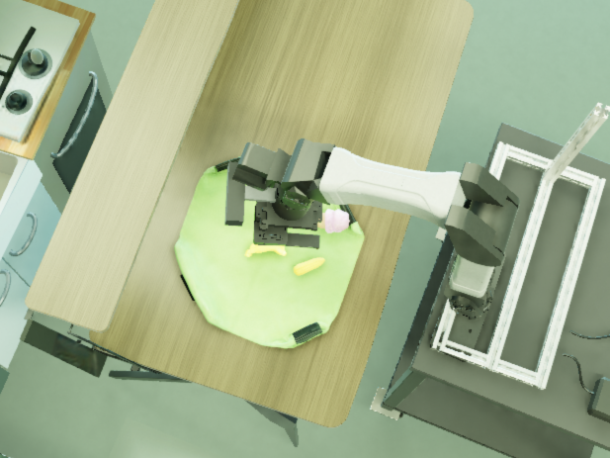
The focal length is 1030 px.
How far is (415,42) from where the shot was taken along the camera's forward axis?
1810 mm

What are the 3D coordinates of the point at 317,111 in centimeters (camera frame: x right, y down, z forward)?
(2.2, -20.1, 176.6)

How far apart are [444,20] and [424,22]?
0.118 ft

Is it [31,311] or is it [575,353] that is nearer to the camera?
[31,311]

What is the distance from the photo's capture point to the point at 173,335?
1.65m

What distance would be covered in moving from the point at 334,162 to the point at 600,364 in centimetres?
64.2

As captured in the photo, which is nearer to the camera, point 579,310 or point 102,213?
point 102,213

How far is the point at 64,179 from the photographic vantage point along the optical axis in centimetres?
220.8

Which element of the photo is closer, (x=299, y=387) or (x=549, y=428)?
(x=299, y=387)

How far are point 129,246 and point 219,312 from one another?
0.19m

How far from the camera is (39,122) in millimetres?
1907

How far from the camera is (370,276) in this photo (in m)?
1.69

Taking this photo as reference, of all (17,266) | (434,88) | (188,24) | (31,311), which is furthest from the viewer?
(17,266)

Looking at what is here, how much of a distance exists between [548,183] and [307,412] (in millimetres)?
570

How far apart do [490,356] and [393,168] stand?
483mm

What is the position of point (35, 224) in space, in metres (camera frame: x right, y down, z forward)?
(-0.530, -0.010, 2.041)

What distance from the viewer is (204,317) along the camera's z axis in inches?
65.28

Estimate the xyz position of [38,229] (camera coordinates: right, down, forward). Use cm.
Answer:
(-55.1, 0.0, 214.7)

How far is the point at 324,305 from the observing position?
5.476 feet

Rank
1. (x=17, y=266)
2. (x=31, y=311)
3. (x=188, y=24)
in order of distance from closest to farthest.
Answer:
(x=31, y=311), (x=188, y=24), (x=17, y=266)

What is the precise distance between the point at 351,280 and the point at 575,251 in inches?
15.17

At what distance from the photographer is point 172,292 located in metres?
1.67

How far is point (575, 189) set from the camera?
1.78 meters
